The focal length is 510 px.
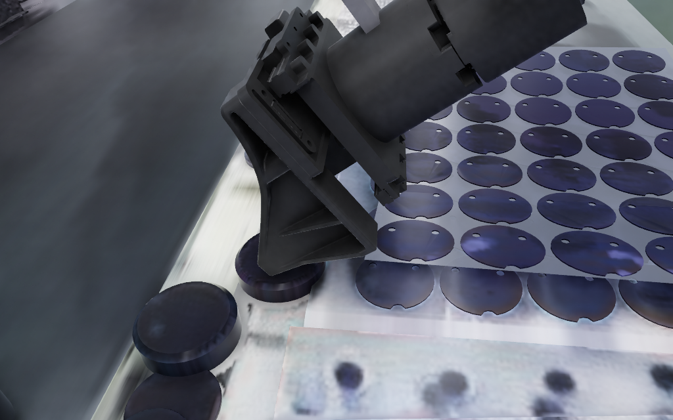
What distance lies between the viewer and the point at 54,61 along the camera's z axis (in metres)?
0.721

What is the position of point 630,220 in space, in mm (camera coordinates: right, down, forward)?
(186, 7, 323)

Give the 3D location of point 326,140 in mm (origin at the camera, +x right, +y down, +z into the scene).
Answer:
(-5, -34, 246)

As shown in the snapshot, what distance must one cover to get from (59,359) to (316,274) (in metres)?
0.170

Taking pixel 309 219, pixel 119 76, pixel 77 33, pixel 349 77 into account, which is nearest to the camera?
pixel 349 77

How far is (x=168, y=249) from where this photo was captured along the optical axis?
396 millimetres

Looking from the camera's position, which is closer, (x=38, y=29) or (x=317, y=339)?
(x=317, y=339)

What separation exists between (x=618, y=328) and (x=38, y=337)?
0.354 metres

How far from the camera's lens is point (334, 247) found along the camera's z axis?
27.2 centimetres

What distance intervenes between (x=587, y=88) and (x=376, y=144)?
0.329 m

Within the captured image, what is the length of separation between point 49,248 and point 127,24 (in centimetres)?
55.4

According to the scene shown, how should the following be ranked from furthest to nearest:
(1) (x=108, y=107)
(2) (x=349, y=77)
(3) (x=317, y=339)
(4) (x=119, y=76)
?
(4) (x=119, y=76), (1) (x=108, y=107), (3) (x=317, y=339), (2) (x=349, y=77)

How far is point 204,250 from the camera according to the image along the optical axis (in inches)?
13.97

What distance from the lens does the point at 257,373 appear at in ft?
0.903

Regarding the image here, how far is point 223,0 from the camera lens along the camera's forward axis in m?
0.905

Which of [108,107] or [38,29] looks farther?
[38,29]

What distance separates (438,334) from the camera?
28.4 cm

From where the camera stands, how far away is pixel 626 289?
0.970 ft

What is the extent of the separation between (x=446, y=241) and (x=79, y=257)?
0.279 metres

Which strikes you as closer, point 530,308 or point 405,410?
point 405,410

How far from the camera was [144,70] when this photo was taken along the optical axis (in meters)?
0.677

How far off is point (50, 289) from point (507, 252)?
315 millimetres

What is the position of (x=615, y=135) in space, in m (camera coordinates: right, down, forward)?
(0.230, -0.062, 0.421)
